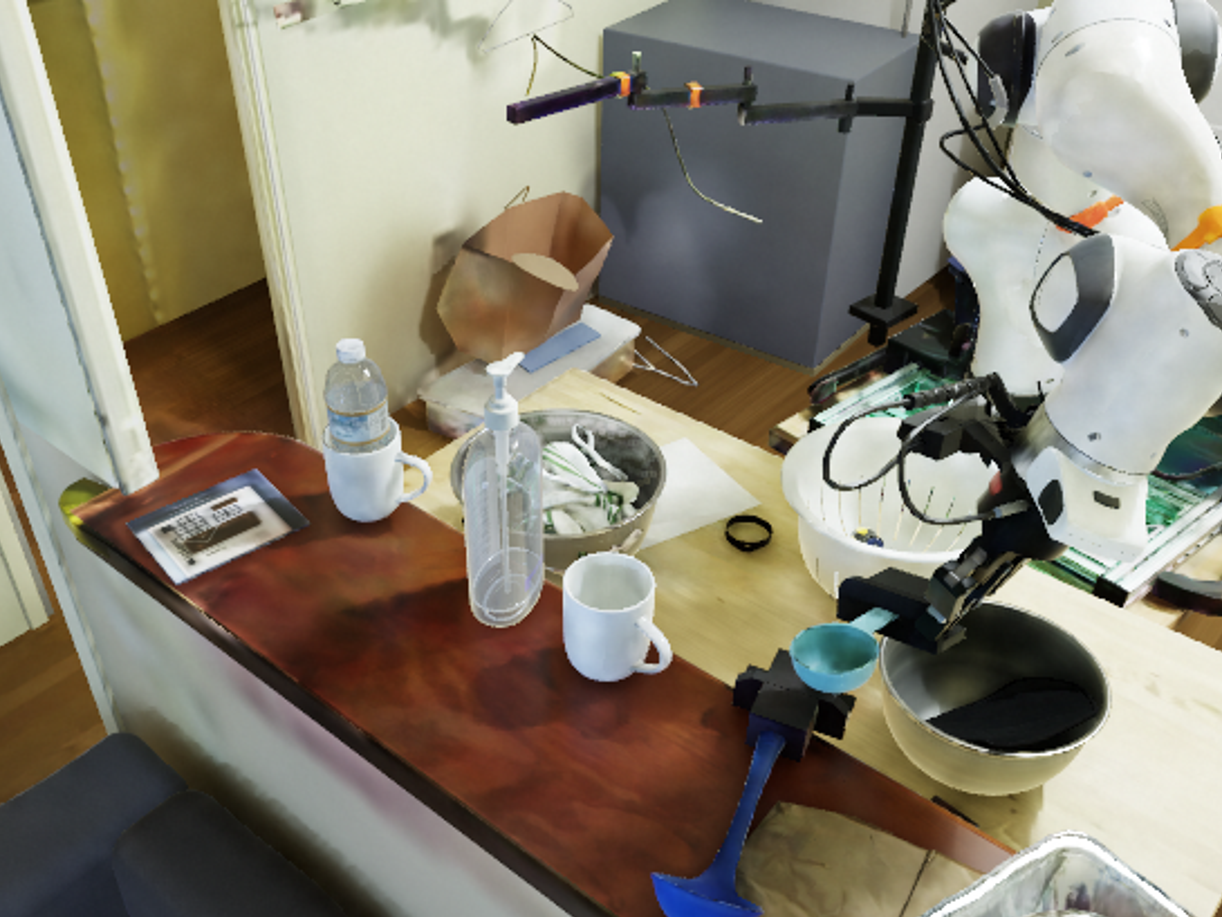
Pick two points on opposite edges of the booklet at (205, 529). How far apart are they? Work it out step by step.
Real span ~ 16.0 cm
Endpoints: (150, 555), (282, 494)
Span in the image = sqrt((282 - 150)**2 + (555 - 494)**2) = 145 px
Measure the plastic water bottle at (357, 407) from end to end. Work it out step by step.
Real span ~ 9.6 cm
Endpoints: (350, 363), (364, 452)
Span in the image = sqrt((364 - 350)**2 + (452 - 363)**2) = 90 px
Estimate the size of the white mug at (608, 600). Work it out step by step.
Real span ~ 11.5 cm
Endpoints: (600, 554), (623, 677)
Span in the image = sqrt((623 - 600)**2 + (677 - 554)**2) = 125 px
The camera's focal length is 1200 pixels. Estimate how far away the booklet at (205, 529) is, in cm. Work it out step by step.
Distance from the camera = focal length * real span / span in the image = 1200 * 16.0 / 145 = 132.4 cm
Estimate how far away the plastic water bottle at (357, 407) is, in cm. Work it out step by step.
Distance from the camera = focal length * real span / span in the image = 1200 * 9.6 / 90 = 128.0 cm
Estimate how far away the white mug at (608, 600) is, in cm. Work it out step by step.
Distance from the camera = focal length * real span / span in the image = 1200 * 11.5 / 125 = 110.4 cm
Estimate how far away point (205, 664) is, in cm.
146.4
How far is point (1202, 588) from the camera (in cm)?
147.2
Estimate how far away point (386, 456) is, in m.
1.256
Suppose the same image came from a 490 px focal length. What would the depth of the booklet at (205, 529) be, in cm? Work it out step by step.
Distance from the camera = focal length * real span / span in the image = 490 * 16.0 / 145 = 54.1 cm
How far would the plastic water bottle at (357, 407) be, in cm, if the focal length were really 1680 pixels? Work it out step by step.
Distance from the camera = focal length * real span / span in the image = 1680 * 9.6 / 90 = 179.2 cm
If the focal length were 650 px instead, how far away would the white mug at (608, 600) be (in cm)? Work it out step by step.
Distance from the camera = focal length * real span / span in the image = 650 * 11.5 / 125 = 59.8 cm
